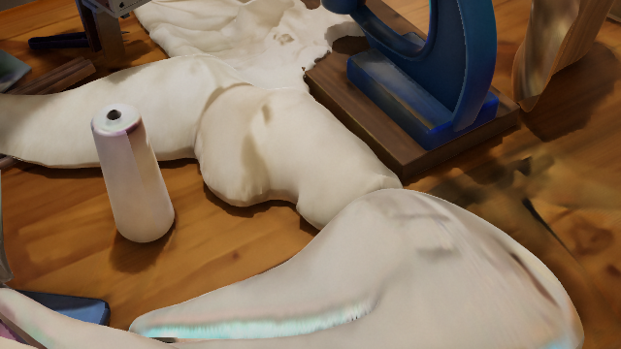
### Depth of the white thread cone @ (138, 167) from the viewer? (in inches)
About 20.7 inches from the camera.

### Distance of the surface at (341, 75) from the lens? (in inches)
About 27.2 inches.

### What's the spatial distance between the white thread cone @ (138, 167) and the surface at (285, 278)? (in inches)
That's roughly 5.4 inches.

